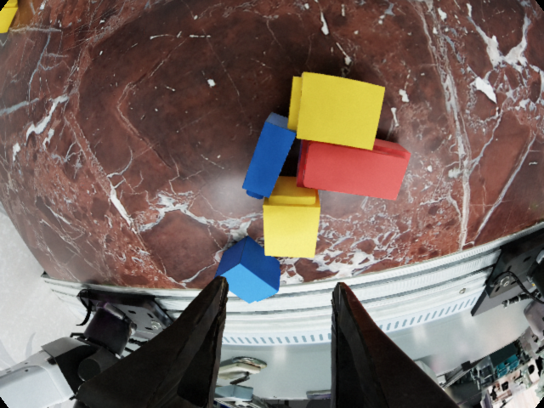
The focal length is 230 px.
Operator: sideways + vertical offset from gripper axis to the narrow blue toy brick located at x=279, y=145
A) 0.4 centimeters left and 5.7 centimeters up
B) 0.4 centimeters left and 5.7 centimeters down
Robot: A) 0.4 centimeters left and 5.7 centimeters up
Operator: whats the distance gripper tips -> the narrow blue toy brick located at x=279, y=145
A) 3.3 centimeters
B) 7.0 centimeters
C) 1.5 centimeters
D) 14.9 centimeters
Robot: B) 7.0 centimeters
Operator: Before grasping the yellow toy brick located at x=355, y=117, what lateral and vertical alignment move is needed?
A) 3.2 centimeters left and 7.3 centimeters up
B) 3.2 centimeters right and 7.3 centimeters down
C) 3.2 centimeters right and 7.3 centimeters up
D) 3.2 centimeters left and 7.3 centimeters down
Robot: C) 3.2 centimeters right and 7.3 centimeters up
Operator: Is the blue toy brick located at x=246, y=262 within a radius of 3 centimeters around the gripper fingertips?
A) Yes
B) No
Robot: B) No
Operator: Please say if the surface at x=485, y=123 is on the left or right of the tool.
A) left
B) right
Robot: B) right
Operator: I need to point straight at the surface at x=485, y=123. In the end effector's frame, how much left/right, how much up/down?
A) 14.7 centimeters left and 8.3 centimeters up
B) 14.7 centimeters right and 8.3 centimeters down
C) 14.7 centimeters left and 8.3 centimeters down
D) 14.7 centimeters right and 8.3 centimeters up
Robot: D) 14.7 centimeters right and 8.3 centimeters up
